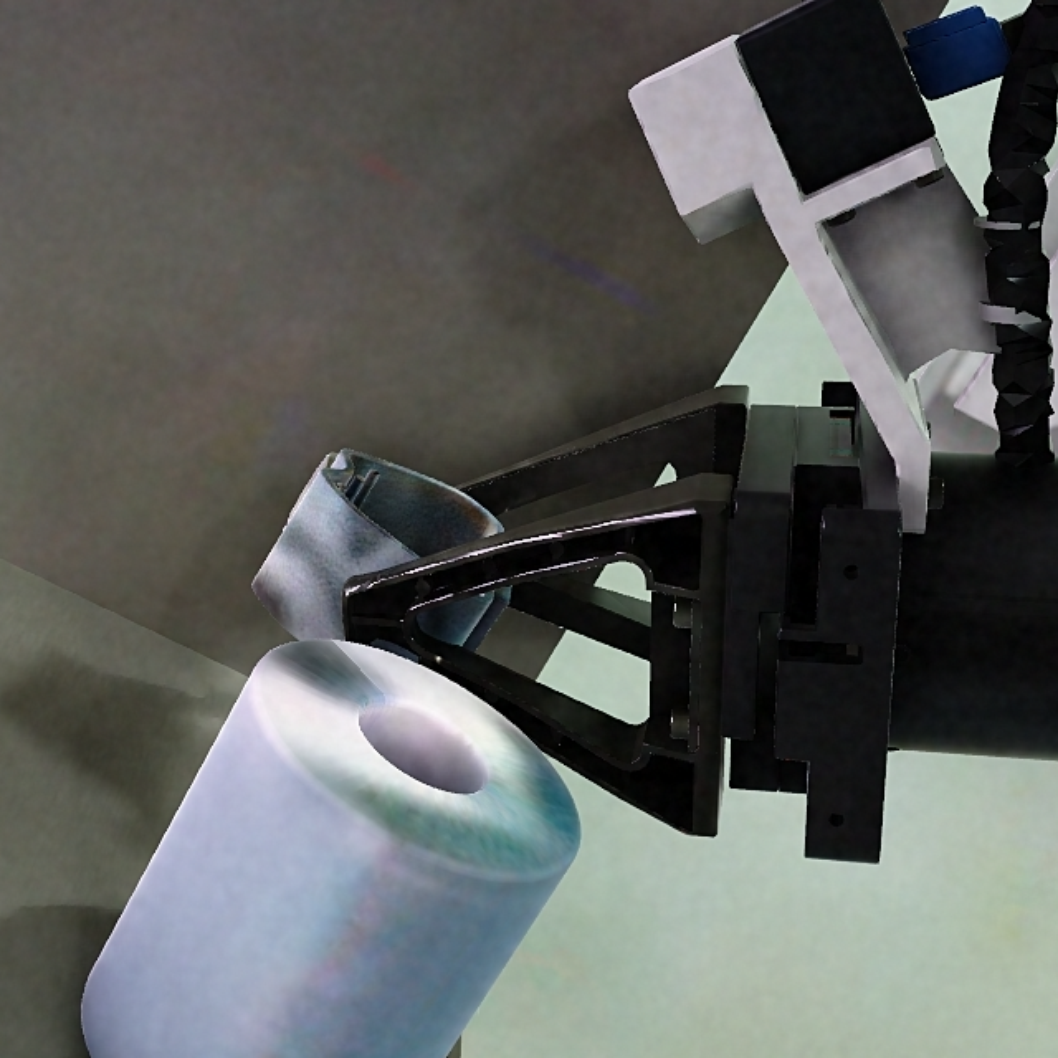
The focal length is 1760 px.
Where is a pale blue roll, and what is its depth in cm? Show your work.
Location: (382, 908)
Edge pixels: (174, 816), (490, 987)
Span in the image = √((490 - 174)² + (987 - 816)²) = 359 px
True span ≈ 5.5 cm
Depth = focal length × true span / span in the image = 1760 × 5.5 / 359 = 27.0 cm
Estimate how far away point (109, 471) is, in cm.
39.7
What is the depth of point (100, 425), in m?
0.393
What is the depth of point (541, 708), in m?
0.322
